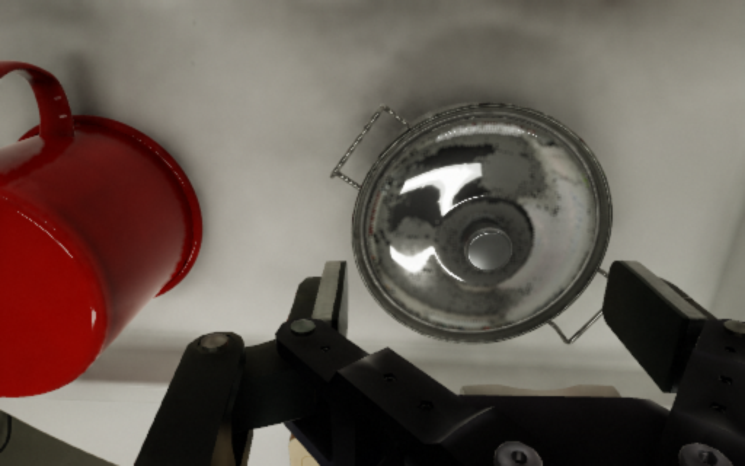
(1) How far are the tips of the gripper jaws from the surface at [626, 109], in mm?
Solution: about 107 mm
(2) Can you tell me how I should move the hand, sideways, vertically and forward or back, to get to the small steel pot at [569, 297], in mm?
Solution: right 47 mm / down 24 mm / forward 26 mm
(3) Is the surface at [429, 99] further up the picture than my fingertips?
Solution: yes
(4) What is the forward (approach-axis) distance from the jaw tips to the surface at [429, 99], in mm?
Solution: about 63 mm
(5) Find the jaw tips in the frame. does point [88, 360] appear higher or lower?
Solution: lower
